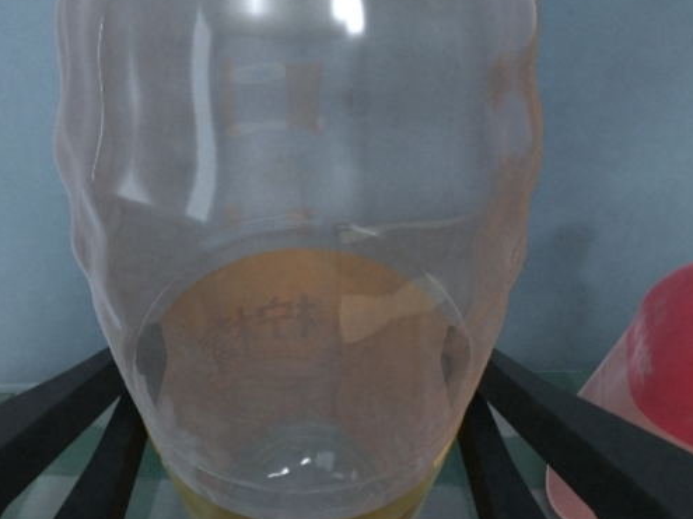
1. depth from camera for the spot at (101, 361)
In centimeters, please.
8.0 centimeters
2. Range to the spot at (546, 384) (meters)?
0.082 meters
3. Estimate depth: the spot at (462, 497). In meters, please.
0.241 meters
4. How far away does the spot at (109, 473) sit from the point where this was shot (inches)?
3.4 inches
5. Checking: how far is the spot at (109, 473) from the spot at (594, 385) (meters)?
0.233 meters
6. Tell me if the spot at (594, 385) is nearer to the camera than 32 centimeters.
yes
